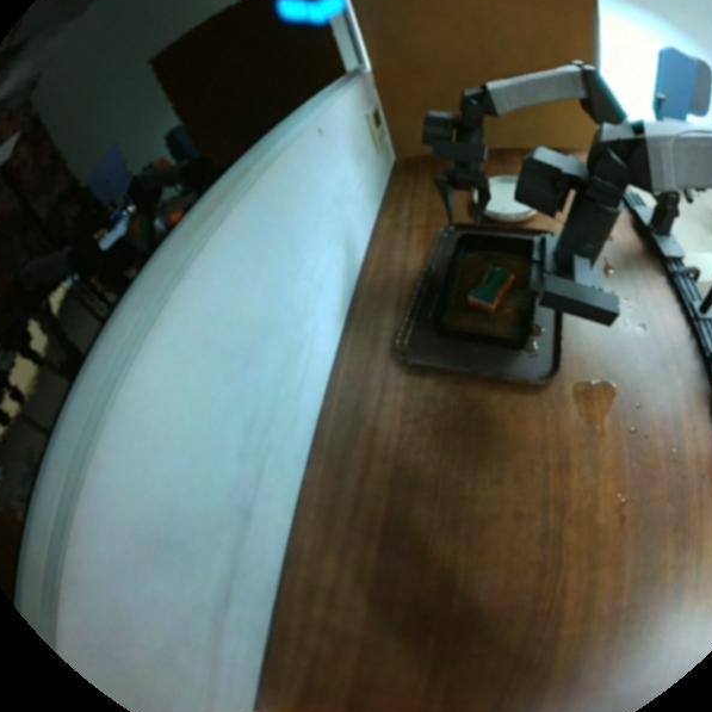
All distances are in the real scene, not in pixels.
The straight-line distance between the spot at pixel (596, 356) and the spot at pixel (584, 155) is 0.849 metres.
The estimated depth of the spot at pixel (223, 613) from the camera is 0.309 metres.
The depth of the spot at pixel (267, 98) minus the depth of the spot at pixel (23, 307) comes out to 0.251 metres.
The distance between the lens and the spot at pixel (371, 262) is 0.754 metres.
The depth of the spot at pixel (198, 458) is 0.315 metres.
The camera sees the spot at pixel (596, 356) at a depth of 0.453 metres.
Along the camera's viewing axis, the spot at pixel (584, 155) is 0.765 metres out.
